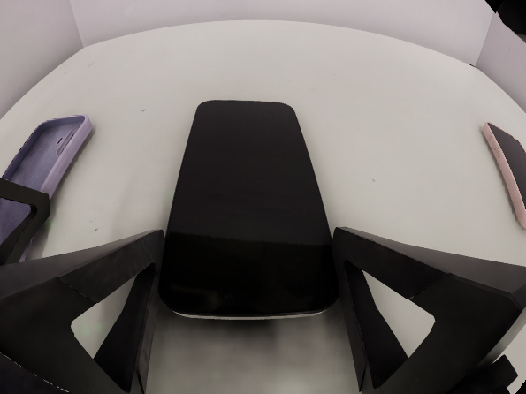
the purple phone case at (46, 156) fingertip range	186 mm
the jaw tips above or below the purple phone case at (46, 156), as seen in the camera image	below
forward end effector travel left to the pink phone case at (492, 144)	76 mm
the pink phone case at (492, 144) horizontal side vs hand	right
